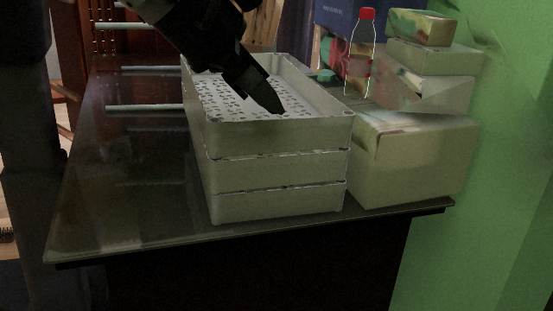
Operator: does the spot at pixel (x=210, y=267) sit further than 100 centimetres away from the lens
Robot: No.
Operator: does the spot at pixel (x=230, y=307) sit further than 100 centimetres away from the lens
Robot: No.
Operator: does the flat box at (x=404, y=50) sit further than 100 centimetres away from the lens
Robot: No.
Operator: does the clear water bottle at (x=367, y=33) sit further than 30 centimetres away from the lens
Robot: Yes.
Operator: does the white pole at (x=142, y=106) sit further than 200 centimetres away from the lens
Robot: No.
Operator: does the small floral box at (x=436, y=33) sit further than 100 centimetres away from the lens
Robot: No.
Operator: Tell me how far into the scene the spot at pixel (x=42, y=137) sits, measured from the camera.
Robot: It's 85.5 centimetres away.
